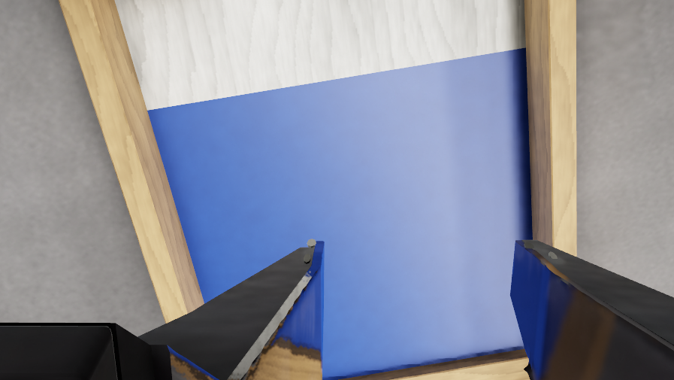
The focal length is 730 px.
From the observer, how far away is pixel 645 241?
0.207 meters

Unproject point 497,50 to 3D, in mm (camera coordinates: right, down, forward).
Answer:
(39, -33, 174)

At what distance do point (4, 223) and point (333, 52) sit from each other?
9.8 cm

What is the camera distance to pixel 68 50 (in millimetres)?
173

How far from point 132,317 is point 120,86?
0.256ft

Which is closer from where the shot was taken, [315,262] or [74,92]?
[315,262]

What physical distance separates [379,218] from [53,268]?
90 mm

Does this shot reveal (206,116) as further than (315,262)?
Yes

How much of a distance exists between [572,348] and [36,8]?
140mm

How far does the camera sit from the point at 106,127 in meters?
0.159

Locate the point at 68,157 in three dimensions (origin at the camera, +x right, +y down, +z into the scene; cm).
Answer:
(-6.8, -0.8, 18.5)

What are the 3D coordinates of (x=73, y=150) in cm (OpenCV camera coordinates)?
(-6.6, -1.0, 18.5)

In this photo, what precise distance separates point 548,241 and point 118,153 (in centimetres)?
10.5

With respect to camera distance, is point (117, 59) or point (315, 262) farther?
point (117, 59)

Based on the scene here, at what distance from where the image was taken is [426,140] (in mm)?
184

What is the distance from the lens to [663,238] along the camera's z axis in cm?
20.7

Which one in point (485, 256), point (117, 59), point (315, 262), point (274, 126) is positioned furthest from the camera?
point (485, 256)

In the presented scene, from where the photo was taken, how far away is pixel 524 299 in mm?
110

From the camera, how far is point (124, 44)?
0.166m

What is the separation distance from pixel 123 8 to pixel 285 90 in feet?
0.134

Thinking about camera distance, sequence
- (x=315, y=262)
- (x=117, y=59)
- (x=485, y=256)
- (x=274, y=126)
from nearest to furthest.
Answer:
1. (x=315, y=262)
2. (x=117, y=59)
3. (x=274, y=126)
4. (x=485, y=256)

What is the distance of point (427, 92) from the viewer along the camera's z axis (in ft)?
0.584

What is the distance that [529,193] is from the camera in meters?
0.192
